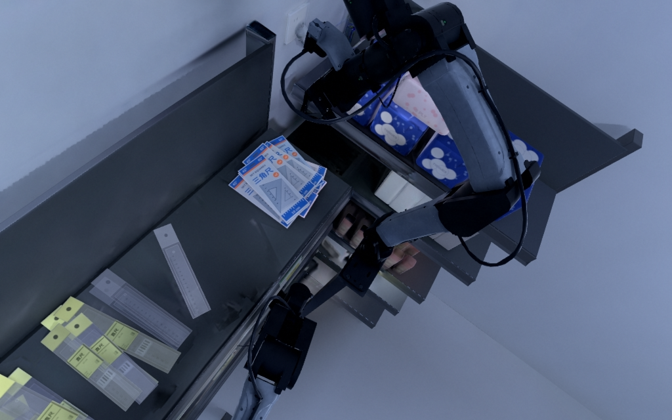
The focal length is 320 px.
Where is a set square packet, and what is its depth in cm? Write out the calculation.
Pixel: (276, 188)
Edge pixels: (250, 162), (298, 213)
Apparent size = sqrt((298 - 250)**2 + (213 - 162)**2) = 70 px
True size ~ 19.1 cm
Distance from the camera = focal length * true size / apparent size = 320 * 19.1 / 70 = 87.3 cm
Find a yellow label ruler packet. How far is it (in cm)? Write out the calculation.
Pixel: (96, 338)
Edge pixels: (73, 319), (148, 394)
Apparent size = sqrt((148 - 73)**2 + (394 - 319)**2) = 106 px
True size ~ 20.8 cm
Distance from the camera = focal length * true size / apparent size = 320 * 20.8 / 106 = 62.8 cm
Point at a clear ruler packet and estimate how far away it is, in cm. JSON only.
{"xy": [98, 292], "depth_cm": 65.4}
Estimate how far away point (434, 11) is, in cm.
37.4
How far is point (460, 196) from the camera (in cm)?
47.1
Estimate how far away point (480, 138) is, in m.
0.404
